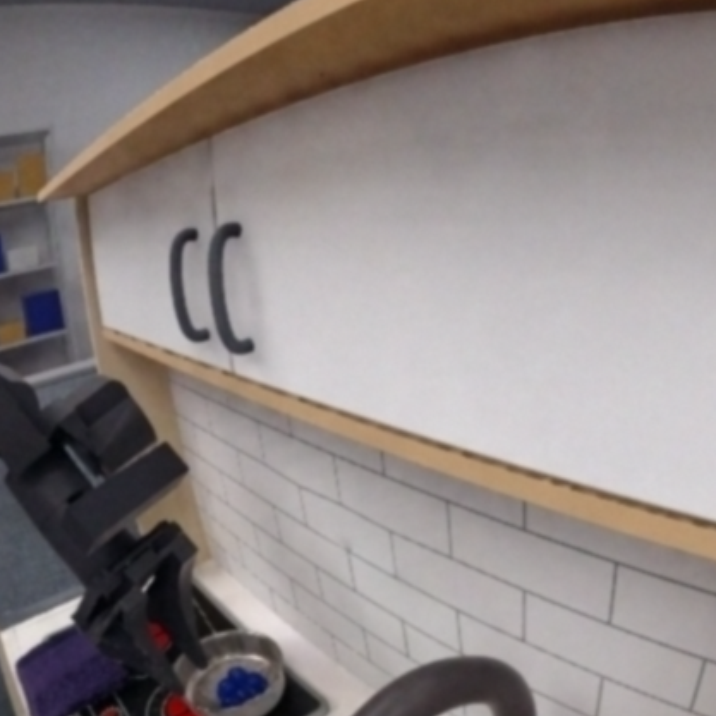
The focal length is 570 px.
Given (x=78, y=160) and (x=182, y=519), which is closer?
(x=78, y=160)

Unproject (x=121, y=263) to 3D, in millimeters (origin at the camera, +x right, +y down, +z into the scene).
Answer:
(-196, -76, 439)

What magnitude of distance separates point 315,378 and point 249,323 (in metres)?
0.056

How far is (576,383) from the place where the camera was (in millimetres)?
145

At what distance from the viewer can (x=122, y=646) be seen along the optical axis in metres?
0.367

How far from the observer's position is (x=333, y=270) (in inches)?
8.52

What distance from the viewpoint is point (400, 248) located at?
0.185 metres

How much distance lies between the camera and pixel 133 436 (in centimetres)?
41.2

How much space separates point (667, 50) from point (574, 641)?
25.9cm

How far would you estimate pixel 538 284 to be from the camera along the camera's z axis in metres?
0.147

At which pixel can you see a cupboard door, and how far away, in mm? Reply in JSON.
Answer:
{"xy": [711, 339], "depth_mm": 112}

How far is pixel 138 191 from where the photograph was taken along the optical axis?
377mm

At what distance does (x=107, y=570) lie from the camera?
33.8 centimetres

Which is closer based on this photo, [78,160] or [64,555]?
[78,160]

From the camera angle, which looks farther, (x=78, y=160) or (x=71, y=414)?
(x=71, y=414)

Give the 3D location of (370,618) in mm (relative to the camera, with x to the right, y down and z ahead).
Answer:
(3, 191, 392)

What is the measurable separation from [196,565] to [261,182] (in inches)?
20.71

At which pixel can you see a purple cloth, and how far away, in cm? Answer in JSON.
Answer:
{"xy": [69, 656], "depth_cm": 45.9}

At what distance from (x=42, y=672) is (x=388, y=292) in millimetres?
512
